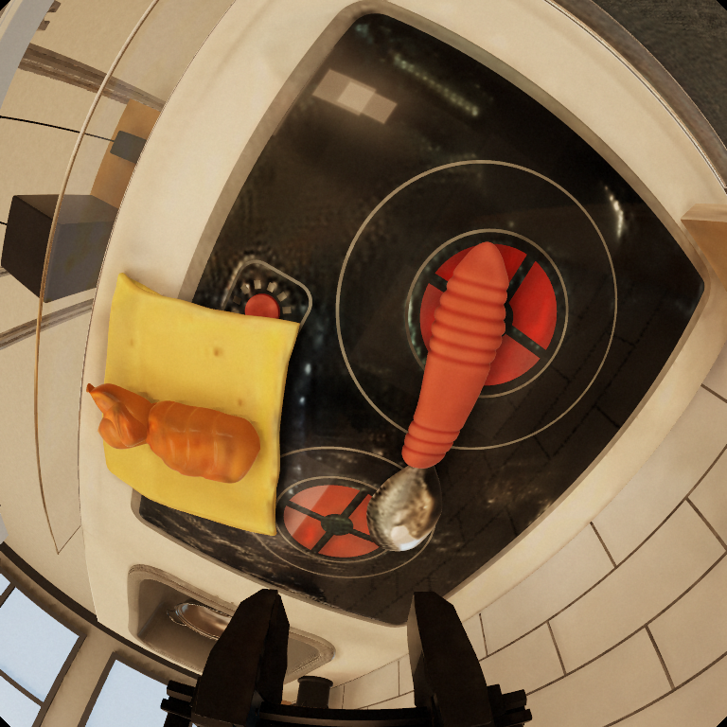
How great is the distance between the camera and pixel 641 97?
0.262ft

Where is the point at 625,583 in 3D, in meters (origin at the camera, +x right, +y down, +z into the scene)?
(0.127, 0.107, 0.112)

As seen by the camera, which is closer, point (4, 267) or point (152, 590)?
point (152, 590)

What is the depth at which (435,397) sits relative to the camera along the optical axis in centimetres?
10.8

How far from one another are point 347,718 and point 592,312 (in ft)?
0.50

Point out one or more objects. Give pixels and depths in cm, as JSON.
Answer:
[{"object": "orange toy", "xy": [235, 440], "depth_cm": 11.5}, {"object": "spoon", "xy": [479, 312], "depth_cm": 9.9}]

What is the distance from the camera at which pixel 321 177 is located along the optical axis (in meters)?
0.10

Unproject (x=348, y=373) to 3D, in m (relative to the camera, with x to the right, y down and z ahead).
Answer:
(-0.005, 0.004, 0.124)

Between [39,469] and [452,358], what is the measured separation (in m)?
0.20

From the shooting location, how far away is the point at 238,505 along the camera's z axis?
141mm

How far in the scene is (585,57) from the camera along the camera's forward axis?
0.08 m

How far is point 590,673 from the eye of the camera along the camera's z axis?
0.09 metres

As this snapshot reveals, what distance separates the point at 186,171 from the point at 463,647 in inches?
6.90

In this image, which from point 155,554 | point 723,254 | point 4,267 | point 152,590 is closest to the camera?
point 723,254

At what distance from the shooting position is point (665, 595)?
8.7 cm

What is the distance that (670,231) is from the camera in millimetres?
96

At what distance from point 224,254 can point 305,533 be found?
0.426 ft

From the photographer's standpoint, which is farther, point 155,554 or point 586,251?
point 155,554
